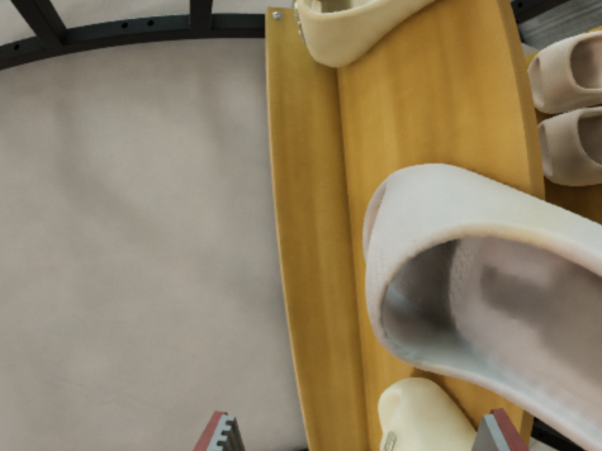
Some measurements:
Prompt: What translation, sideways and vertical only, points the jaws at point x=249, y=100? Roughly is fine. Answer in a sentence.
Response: Adjust 0.13 meters to the left and 0.14 meters up.

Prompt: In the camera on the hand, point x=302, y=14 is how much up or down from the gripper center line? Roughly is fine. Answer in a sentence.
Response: Nudge it 0.19 meters up.

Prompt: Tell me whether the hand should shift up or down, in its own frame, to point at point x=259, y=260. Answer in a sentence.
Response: In the gripper's frame, pointing straight at point x=259, y=260 requires the gripper to move down.

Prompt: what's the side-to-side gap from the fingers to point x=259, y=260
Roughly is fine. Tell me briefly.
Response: Maybe 0.11 meters to the left.

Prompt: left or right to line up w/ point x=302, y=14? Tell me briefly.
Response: My answer: left.

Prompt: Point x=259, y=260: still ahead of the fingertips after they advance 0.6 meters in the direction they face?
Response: No.

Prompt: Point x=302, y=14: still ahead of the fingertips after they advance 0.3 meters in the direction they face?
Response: No.

